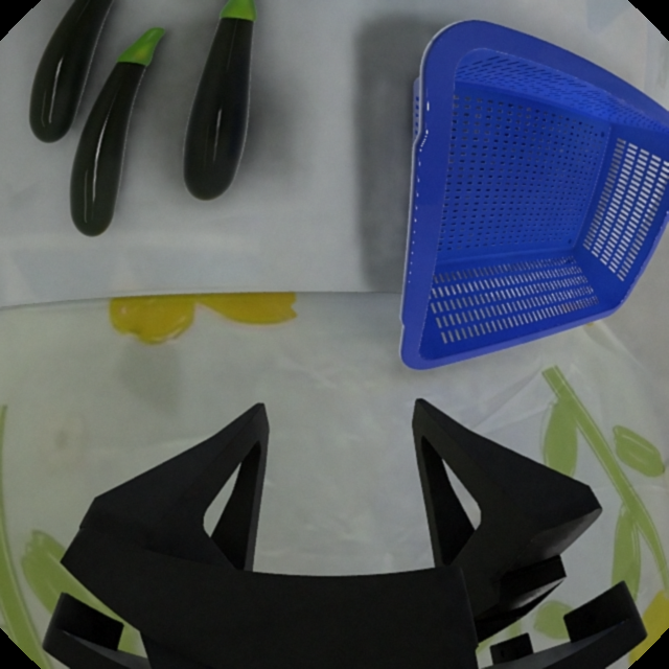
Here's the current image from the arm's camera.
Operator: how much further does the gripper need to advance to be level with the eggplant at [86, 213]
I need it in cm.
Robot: 9.9cm.
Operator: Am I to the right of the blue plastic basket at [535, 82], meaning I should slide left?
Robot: Nope.
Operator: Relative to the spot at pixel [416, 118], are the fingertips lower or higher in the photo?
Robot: Lower.
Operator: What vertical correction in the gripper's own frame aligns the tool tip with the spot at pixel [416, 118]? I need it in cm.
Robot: 14.3cm up.
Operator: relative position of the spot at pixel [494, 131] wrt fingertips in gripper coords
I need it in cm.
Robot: 14.7cm right, 15.2cm up and 18.8cm forward.
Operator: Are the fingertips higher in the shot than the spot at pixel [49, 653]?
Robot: Yep.
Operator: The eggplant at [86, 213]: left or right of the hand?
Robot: Left.
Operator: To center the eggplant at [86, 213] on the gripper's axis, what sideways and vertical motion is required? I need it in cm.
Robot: 19.0cm left and 8.7cm up.
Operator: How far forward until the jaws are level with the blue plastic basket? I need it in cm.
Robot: 11.6cm.
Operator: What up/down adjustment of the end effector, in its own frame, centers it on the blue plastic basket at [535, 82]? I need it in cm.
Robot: 18.5cm up.
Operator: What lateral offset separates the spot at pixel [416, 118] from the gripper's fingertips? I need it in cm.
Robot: 6.1cm right.
